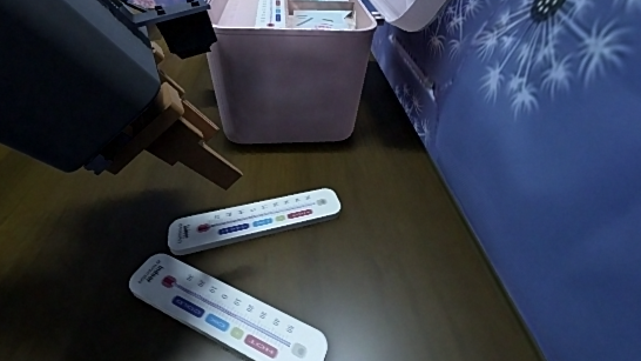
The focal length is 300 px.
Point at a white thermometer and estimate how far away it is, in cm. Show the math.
Position in the image: (310, 211)
Endpoints: (168, 240), (338, 199)
Size in the image = √((338 − 168)² + (240 − 199)²) = 175 px
Physical size ≈ 14.3 cm
Depth = focal length × physical size / size in the image = 300 × 14.3 / 175 = 24.5 cm
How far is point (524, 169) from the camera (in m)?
0.212
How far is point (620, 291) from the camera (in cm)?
15.4
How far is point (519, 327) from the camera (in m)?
0.211
